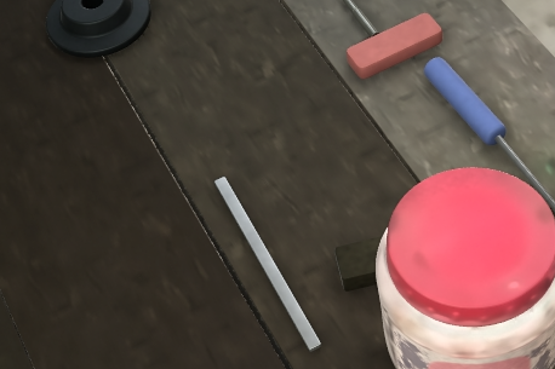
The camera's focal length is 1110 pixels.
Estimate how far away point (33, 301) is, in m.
0.778
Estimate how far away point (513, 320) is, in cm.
62.4
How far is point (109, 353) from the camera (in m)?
0.749
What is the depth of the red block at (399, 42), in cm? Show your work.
Physical size ≈ 7.7 cm
Edge pixels: (350, 66), (438, 24)
Size in pixels = sqrt((438 - 350)^2 + (66 - 24)^2) = 98 px
Distance from the camera = focal length * physical size / size in pixels = 1110 * 7.7 / 98 = 87.2 cm
